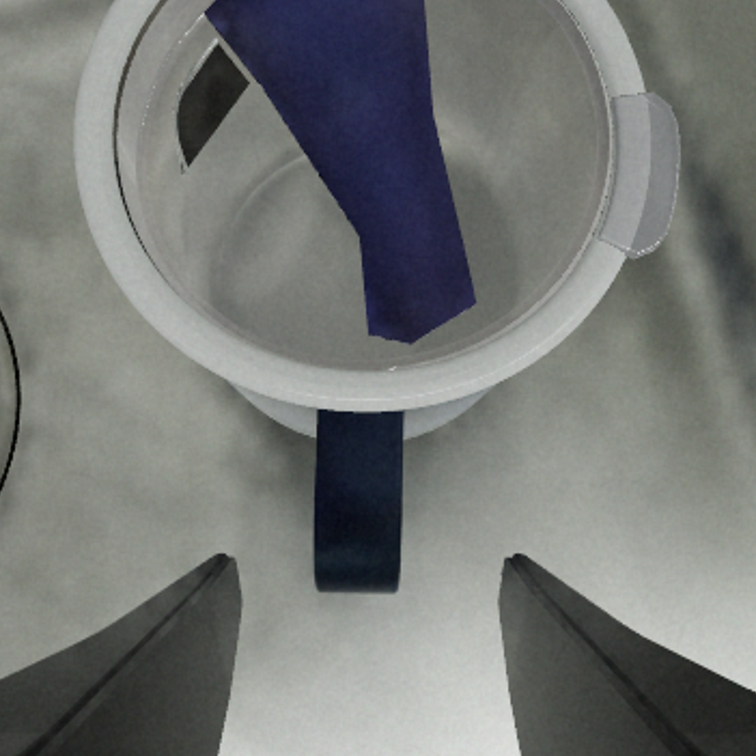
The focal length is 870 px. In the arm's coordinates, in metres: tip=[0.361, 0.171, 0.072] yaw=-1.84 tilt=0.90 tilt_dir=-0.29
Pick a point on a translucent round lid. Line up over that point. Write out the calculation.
Translucent round lid: pixel (360, 74)
Where the gripper would land: (368, 569)
Gap right in the image ≈ -0.001 m
Gap up in the image ≈ 0.080 m
Image right, in the arm's axes = (cos(yaw), sin(yaw)) = (cos(-1.84), sin(-1.84)) = (-0.266, -0.964)
Image up, in the arm's axes = (-sin(yaw), cos(yaw)) = (0.964, -0.266)
Move = gap right * image right + gap up * image up = -0.001 * (-0.266, -0.964) + 0.080 * (0.964, -0.266) = (0.077, -0.020) m
Target = tip + move = (0.361, 0.171) + (0.077, -0.020) = (0.438, 0.151) m
Distance to move = sqrt(0.077^2 + (-0.020)^2) = 0.080 m
Lined up to begin with (within 0.02 m)? 0.080 >= 0.02, so no
